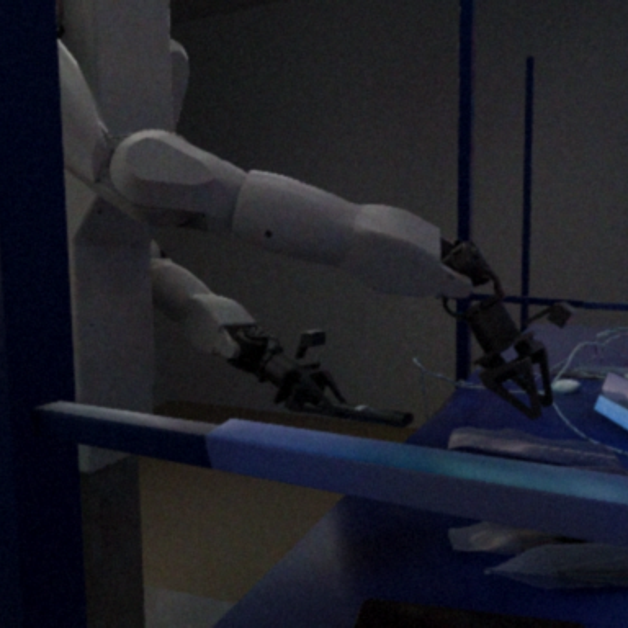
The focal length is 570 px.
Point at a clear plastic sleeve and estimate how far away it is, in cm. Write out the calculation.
Location: (532, 445)
Opposite edges: (451, 434), (618, 457)
Size in the image = √((618 − 451)² + (457 − 434)²) = 169 px
Actual size ≈ 22.1 cm
Distance = focal length × actual size ÷ size in the image = 570 × 22.1 ÷ 169 = 74.5 cm
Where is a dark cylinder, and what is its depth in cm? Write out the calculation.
Location: (398, 421)
Opposite edges: (345, 411), (413, 421)
Size in the image = √((413 − 345)² + (421 − 411)²) = 69 px
Actual size ≈ 11.5 cm
Distance = focal length × actual size ÷ size in the image = 570 × 11.5 ÷ 69 = 95.0 cm
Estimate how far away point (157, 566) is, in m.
1.91
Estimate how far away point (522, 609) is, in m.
0.43
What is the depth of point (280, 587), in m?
0.46
